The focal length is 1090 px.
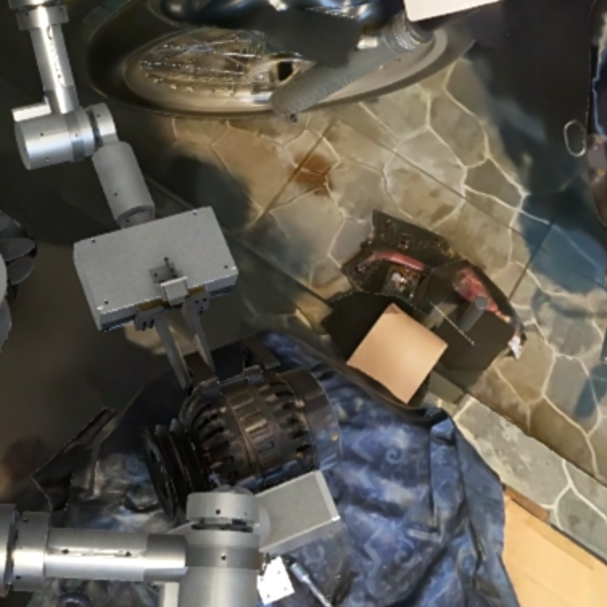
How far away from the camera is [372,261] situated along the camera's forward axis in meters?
1.81

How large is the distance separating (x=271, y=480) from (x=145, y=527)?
0.532ft

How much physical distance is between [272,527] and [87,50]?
90.6cm

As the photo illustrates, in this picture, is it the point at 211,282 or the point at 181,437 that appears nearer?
the point at 181,437

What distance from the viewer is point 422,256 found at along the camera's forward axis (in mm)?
1885

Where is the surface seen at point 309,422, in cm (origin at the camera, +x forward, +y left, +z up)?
(105.4, -0.6, -11.4)

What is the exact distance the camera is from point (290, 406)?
3.461ft

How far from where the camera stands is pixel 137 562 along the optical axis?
73.8 cm

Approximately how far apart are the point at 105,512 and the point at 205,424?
15.6 cm

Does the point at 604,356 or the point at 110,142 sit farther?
the point at 604,356

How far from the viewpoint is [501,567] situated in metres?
1.14

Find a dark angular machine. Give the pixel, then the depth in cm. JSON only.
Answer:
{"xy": [467, 321], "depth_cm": 170.1}

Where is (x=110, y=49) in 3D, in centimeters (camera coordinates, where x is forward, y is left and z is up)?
(150.9, 27.0, 35.5)

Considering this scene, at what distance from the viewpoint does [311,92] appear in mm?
1575

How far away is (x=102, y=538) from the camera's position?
29.19 inches

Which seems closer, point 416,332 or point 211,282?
point 211,282

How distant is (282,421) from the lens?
1.04 m

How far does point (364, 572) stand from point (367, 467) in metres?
0.11
